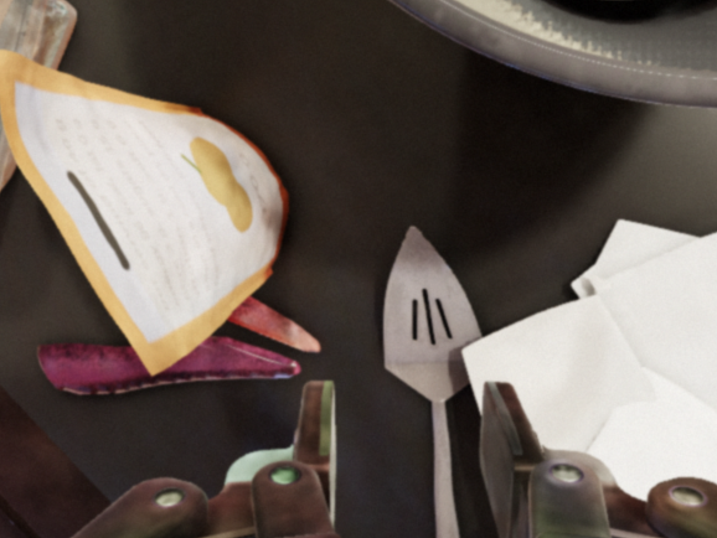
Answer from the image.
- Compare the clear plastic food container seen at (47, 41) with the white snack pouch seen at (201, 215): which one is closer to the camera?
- The white snack pouch
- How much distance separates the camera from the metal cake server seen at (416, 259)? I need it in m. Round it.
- 0.43 m
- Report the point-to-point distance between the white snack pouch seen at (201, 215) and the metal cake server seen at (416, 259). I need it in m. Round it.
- 0.12 m
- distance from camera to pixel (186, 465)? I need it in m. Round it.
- 0.53 m
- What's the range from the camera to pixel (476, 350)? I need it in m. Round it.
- 0.44 m
